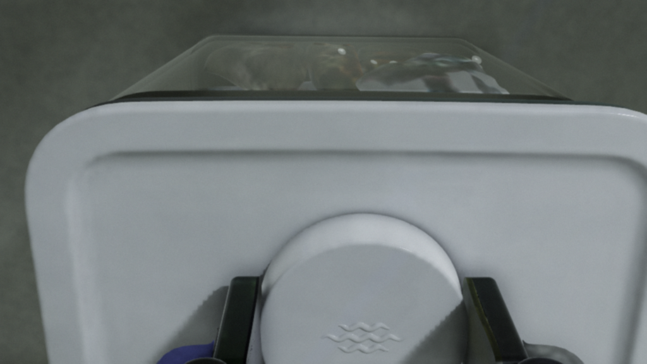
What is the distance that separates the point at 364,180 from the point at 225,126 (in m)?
0.035

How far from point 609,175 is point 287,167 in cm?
7.6

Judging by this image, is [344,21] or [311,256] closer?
[311,256]

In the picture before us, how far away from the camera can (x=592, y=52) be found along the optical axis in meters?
0.352

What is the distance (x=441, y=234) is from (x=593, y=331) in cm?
4.9

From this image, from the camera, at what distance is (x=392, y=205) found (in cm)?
17.4

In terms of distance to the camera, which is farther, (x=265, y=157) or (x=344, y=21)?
(x=344, y=21)

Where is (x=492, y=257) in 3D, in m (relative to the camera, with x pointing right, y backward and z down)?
(0.042, -0.179, 0.019)

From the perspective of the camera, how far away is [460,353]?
17.3 centimetres

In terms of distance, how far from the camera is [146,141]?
0.541ft

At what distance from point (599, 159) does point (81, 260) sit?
0.126 meters

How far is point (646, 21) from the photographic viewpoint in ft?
1.137

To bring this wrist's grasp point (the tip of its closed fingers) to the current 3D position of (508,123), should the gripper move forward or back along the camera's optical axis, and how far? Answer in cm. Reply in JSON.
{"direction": "back", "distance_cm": 1.9}

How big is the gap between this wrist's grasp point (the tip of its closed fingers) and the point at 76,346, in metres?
0.074

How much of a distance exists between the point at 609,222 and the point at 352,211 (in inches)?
2.46

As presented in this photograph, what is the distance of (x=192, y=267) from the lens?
0.590 feet

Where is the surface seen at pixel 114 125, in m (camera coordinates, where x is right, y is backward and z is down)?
(-0.047, -0.163, -0.013)

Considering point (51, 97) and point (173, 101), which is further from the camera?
point (51, 97)

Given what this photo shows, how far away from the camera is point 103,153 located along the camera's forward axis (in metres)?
0.166

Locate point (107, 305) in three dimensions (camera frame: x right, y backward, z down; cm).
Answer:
(-5.5, -18.3, 3.1)

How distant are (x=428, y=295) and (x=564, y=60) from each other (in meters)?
0.225

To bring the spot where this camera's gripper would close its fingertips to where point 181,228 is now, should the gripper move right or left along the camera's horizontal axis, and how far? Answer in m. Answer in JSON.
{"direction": "left", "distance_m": 0.044}

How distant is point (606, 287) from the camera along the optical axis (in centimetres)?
18.2

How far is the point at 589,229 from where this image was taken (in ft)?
0.578

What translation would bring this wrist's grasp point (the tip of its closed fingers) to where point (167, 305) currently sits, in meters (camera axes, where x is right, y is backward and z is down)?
(-0.049, -0.001, 0.001)
